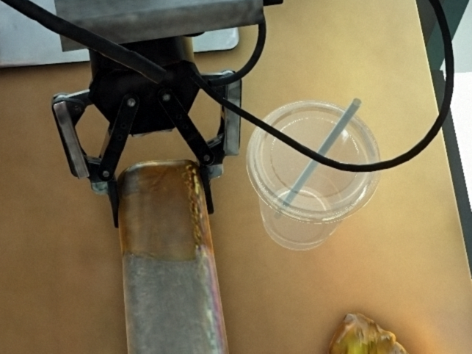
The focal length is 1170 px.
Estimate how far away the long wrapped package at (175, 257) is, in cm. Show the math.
Physical size ≈ 6.7 cm
Edge pixels: (122, 262), (214, 255)
Apparent size = √((214 - 122)² + (262 - 255)²) = 92 px
Distance = focal length × physical size / apparent size = 1170 × 6.7 / 92 = 85.2 cm
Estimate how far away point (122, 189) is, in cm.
87.3
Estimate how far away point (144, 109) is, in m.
0.860
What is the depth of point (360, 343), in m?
0.856
